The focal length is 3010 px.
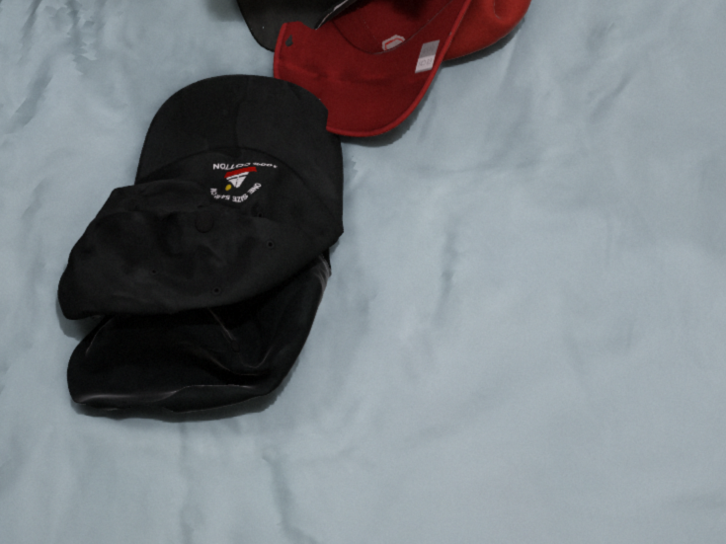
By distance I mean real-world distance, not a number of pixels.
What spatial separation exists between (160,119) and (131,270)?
182mm

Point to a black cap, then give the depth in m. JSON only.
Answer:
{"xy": [229, 204], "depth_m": 2.395}

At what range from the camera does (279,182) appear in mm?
2421

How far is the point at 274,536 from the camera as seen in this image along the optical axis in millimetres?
2359

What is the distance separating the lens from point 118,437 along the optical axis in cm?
236.5

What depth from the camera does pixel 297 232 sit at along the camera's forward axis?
2368 mm

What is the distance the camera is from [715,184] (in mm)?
2476

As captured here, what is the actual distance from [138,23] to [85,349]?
287mm

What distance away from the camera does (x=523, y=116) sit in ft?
8.19

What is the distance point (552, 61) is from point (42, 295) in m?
0.47

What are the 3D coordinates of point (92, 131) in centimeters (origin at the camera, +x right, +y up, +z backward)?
(-22.2, 11.5, -247.3)

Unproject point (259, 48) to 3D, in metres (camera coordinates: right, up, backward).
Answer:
(-0.086, 0.186, -2.500)

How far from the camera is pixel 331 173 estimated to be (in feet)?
8.10

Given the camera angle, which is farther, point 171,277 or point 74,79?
point 74,79

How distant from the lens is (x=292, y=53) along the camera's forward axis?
98.29 inches

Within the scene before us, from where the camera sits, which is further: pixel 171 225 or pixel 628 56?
pixel 628 56

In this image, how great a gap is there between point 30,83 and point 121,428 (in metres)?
0.31
